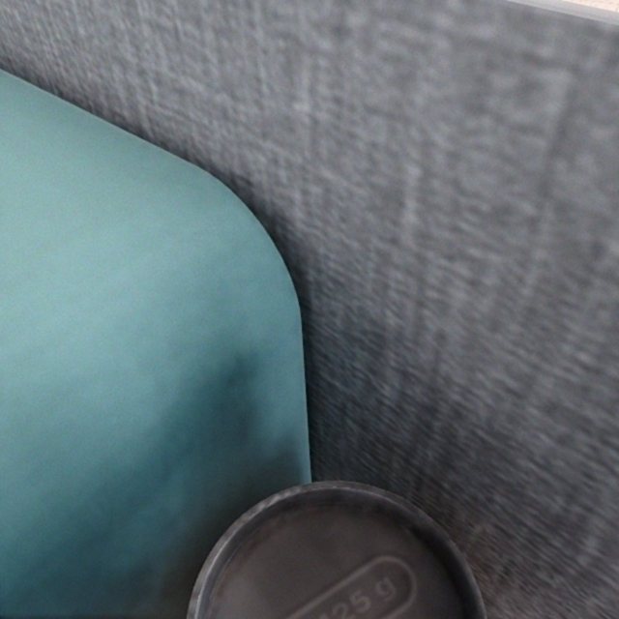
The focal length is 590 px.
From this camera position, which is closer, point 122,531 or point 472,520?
point 122,531

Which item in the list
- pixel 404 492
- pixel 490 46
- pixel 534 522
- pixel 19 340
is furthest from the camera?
pixel 404 492

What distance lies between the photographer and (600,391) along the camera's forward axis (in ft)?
0.324

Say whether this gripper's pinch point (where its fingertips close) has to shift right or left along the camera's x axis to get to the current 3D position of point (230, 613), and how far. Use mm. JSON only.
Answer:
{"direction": "left", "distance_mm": 23}

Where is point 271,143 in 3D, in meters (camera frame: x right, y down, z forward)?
(-0.008, -0.035, 0.126)

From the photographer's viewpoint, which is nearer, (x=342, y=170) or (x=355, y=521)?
(x=342, y=170)

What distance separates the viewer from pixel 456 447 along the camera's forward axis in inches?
5.45

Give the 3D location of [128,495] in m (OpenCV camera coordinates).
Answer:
(-0.037, 0.038, 0.120)

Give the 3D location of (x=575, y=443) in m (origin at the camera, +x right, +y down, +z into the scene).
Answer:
(0.050, 0.025, 0.109)

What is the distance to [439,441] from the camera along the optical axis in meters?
0.142

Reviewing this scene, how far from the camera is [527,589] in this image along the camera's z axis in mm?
150

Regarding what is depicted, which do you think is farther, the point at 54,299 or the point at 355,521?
the point at 355,521

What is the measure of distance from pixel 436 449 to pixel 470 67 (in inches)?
3.64

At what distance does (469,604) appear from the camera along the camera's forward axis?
13.2cm

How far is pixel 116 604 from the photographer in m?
0.134

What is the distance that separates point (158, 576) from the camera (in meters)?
0.144

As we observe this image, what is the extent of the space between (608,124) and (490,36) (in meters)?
0.020

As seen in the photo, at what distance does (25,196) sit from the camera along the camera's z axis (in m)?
0.133

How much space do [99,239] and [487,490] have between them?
10.4 cm

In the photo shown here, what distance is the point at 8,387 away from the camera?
0.334 feet

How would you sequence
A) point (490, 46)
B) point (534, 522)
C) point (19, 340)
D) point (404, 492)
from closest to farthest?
point (490, 46), point (19, 340), point (534, 522), point (404, 492)

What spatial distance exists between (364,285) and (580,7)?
0.227ft

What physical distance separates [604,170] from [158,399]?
0.088m

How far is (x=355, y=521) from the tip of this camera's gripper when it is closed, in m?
0.027

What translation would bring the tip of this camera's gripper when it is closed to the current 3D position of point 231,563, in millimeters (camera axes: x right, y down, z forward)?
(-24, -18, -2)

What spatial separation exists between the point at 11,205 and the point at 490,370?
109 millimetres

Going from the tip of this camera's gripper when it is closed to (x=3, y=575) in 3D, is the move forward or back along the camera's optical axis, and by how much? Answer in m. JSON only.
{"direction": "back", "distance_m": 0.046}
